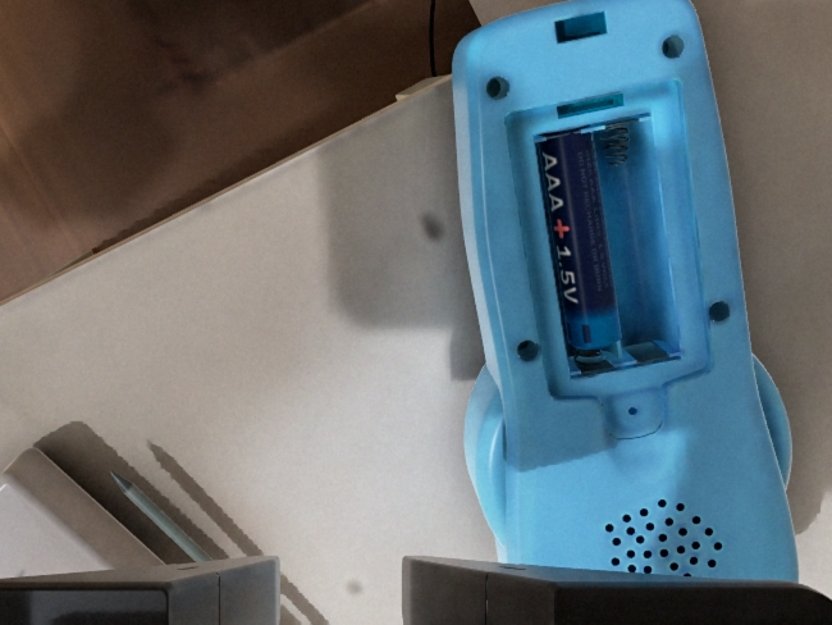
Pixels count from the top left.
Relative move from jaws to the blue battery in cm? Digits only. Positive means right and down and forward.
+4.9, -5.0, +2.6
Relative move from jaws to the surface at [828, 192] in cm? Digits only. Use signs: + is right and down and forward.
+11.4, -6.9, +4.9
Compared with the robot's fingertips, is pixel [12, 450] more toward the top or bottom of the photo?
top
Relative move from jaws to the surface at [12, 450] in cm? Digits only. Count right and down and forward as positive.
-8.0, -0.6, +6.1
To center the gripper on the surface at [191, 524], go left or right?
left
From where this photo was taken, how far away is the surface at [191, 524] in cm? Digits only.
21.4
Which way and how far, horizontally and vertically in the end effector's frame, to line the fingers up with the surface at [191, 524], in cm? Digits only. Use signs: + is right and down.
-3.6, +1.3
